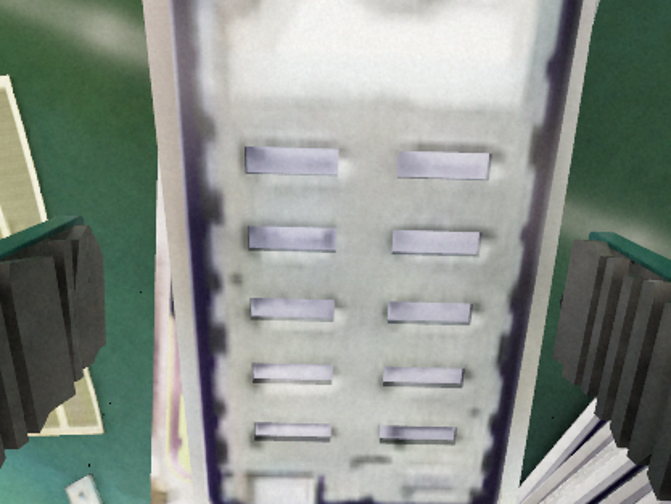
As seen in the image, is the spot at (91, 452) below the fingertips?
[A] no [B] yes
B
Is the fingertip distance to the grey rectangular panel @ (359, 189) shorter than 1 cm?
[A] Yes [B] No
B
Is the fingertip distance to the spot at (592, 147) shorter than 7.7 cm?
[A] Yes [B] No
B
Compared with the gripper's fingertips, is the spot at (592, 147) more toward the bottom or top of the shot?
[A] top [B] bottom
A
